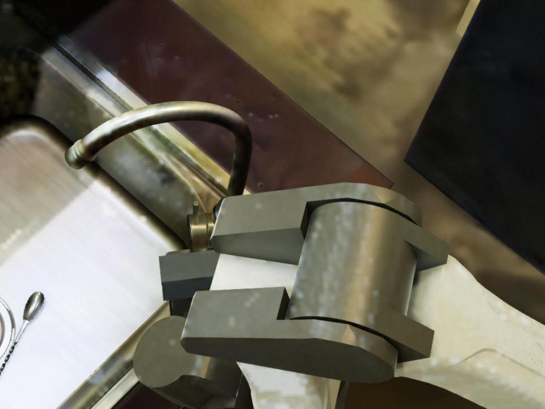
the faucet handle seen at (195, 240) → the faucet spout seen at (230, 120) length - 22 centimetres.
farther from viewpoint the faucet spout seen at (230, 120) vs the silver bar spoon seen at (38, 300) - The silver bar spoon.
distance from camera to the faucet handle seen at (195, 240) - 100 centimetres.
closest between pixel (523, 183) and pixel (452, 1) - Pixel (523, 183).
